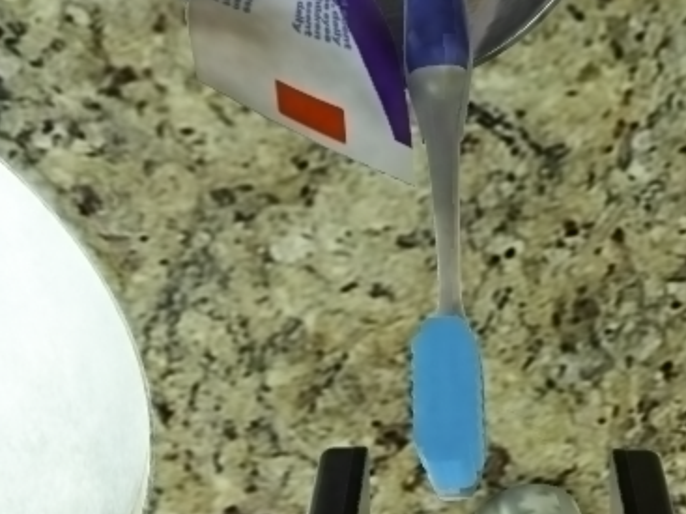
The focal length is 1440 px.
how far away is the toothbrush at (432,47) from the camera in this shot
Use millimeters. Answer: 250 millimeters, roughly.
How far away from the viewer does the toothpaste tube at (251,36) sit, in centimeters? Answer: Roughly 23.8 centimeters from the viewpoint.
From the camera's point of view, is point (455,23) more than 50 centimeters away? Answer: No.
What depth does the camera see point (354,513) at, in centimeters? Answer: Looks like 17.5 centimeters.
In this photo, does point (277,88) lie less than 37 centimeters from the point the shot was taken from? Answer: Yes.
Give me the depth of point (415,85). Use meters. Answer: 0.250 meters from the camera.
